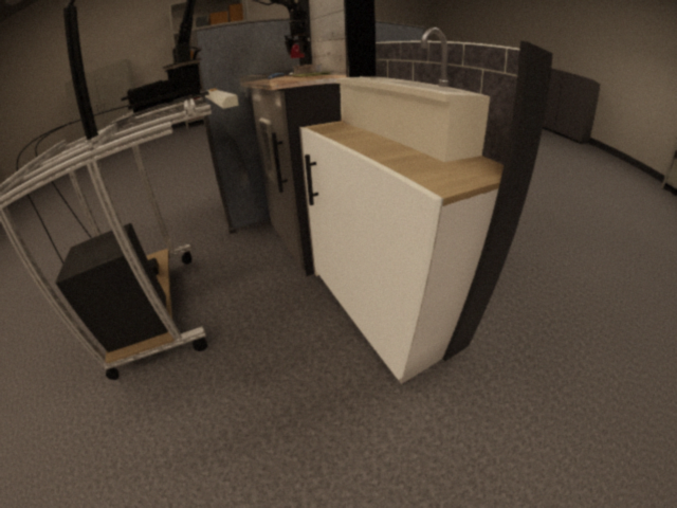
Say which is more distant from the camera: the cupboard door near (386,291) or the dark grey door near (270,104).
the dark grey door

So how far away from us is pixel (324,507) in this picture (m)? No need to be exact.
0.42 m

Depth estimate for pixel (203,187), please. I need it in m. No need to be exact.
1.63 m

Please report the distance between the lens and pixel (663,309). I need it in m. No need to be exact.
0.67 m

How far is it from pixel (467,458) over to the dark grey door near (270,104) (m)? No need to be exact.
0.98 m

